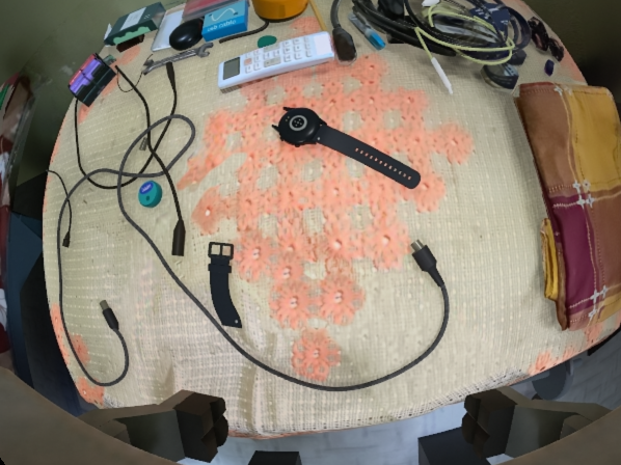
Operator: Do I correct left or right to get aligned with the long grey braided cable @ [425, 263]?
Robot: Right, no doubt.
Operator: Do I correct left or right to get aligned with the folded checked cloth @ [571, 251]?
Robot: Right, no doubt.
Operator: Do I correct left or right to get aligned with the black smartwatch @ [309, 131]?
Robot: Left, no doubt.
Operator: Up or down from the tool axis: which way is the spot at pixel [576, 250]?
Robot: It's up.
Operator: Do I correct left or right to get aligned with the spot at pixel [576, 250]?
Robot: Right, no doubt.
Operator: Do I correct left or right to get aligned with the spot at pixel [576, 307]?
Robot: Right, no doubt.
